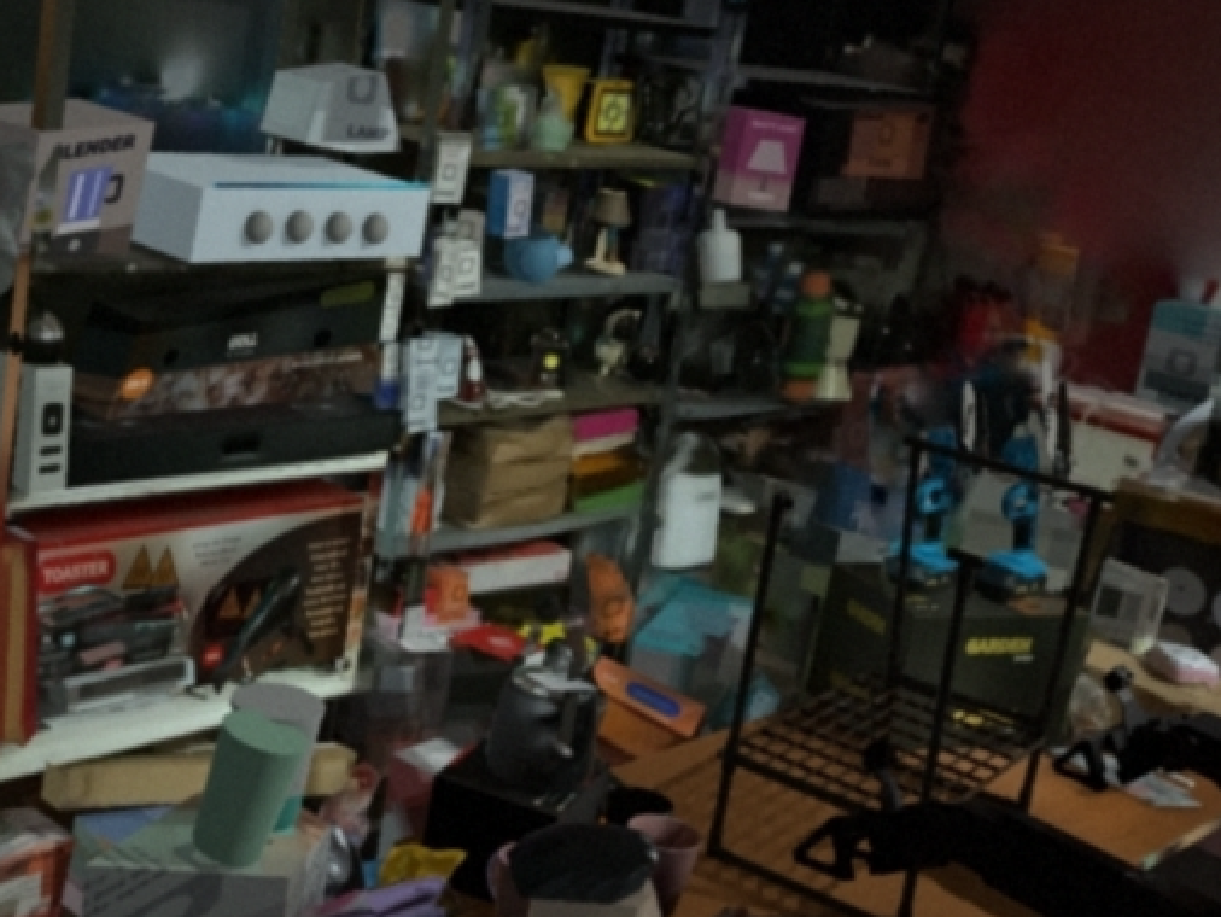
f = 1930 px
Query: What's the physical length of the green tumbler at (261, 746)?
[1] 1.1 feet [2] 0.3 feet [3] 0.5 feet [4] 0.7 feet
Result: 3
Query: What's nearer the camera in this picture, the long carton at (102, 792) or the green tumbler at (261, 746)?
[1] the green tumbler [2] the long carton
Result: 1
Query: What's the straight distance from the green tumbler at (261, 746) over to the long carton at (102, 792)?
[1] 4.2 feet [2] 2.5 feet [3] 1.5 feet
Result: 1
